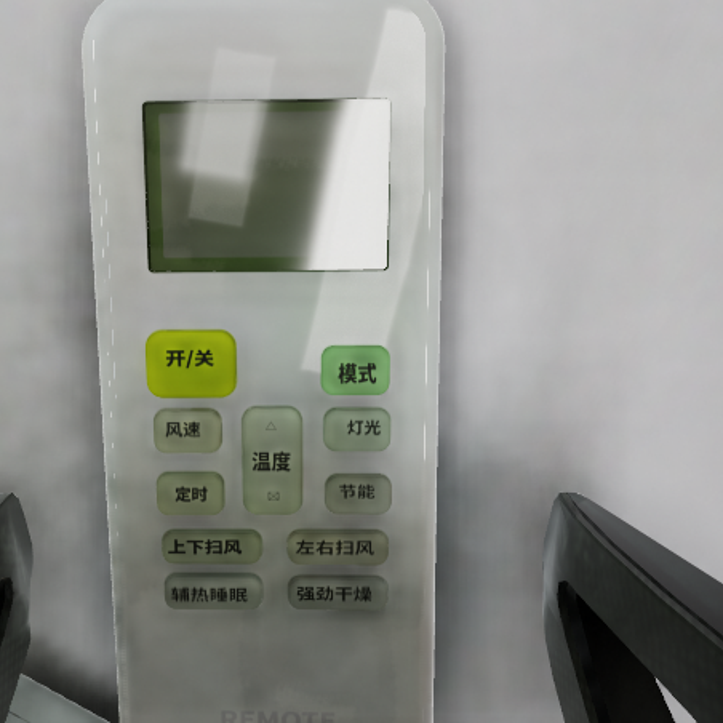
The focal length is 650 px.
In a straight line, how far is the white remote at pixel [263, 395] from the fingertips (meters)?
0.021 m.
From the wrist camera, does the surface at [432, 35] show up left or right of the gripper?
A. left B. right
B
In the tool frame, what's the up-or-down component of the offset to the surface at [432, 35] from the tool axis?
A. 0.065 m up B. 0.065 m down
A
Measured only along the gripper's pointing direction, how far away from the fingertips is the surface at [432, 35]?
A. 0.157 m B. 0.072 m C. 0.033 m D. 0.015 m
C
